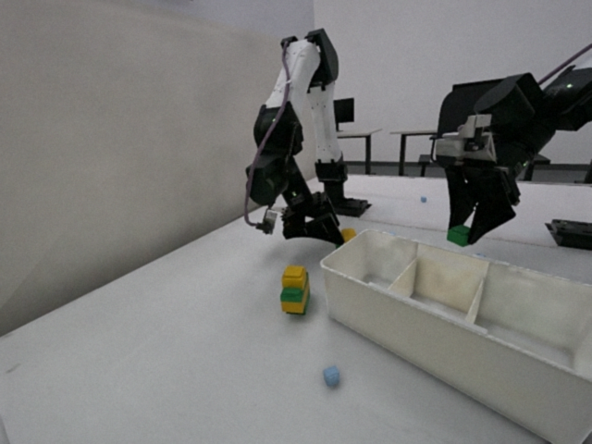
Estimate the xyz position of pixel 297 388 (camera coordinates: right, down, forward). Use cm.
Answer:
(0.2, 19.3, 29.2)

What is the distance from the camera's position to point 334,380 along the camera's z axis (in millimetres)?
289

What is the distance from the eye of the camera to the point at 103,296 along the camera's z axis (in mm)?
496

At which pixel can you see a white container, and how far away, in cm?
(416, 302), 26.8 cm

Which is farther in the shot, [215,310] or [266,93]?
[266,93]

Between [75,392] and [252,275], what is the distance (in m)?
0.293

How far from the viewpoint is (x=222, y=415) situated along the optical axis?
0.896 feet

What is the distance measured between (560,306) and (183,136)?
2.597 ft

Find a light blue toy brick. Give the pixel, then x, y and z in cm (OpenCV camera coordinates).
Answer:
[329, 372], at (3.9, 17.3, 29.0)

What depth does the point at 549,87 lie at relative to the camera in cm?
40.1

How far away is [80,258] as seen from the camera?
0.541 m

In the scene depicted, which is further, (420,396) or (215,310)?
(215,310)

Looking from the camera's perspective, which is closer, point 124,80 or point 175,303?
point 175,303

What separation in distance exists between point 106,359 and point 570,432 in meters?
0.516

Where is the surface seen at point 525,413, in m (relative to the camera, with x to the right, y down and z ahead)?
(0.210, 0.175, 0.230)

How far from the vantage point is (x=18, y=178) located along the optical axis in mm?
450

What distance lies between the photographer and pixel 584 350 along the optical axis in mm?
271

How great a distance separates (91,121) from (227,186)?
369mm

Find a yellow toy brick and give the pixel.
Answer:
(290, 277)

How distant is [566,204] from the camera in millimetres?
677
